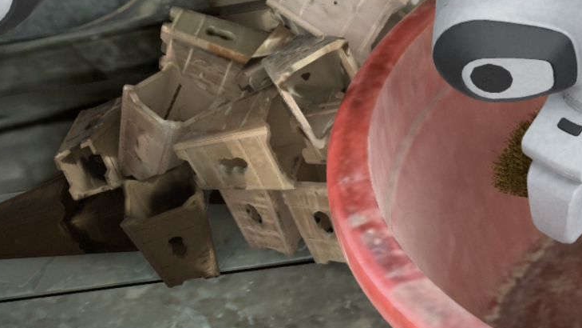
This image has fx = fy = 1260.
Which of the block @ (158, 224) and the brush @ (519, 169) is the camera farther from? the block
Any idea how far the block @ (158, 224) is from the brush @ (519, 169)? 1.4ft
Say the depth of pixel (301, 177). 4.7ft
